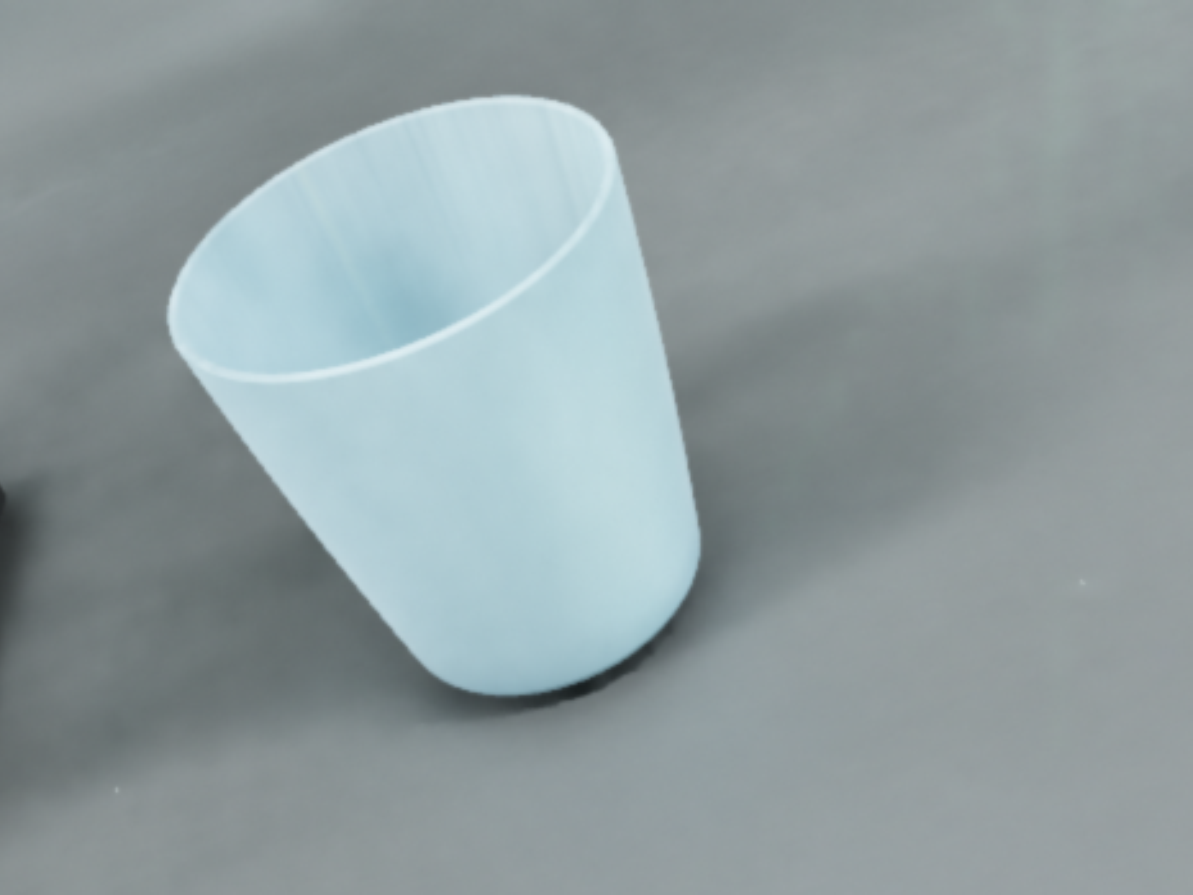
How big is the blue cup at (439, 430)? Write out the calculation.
Physical size ~ 10.1 cm
Opposite edges: (364, 128), (506, 694)
Apparent size = sqrt((506 - 364)**2 + (694 - 128)**2) = 584 px
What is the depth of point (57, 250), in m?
0.516
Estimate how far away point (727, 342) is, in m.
0.367
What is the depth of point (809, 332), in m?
0.360
